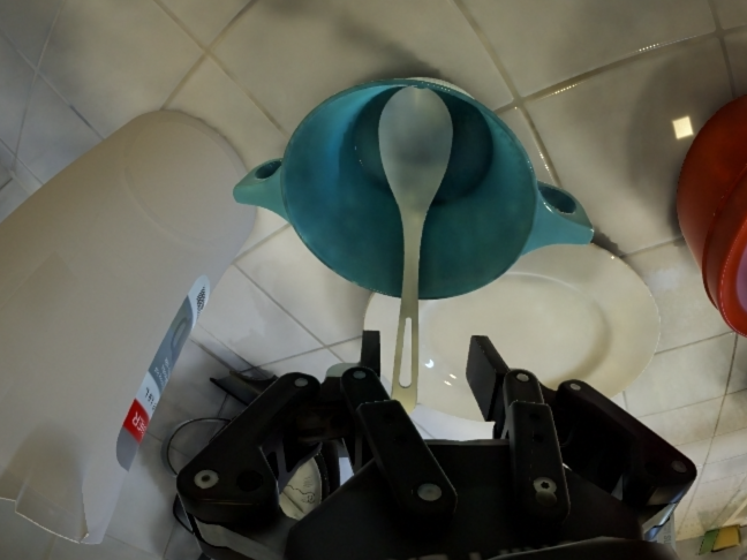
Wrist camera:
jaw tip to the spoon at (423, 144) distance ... 4 inches
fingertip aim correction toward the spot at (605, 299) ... 5 inches right; 1 inch up
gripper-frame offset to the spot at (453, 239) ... 1 inch right; 2 inches up; 1 inch forward
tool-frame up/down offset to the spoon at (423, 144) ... 4 inches up
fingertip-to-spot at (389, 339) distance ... 4 inches
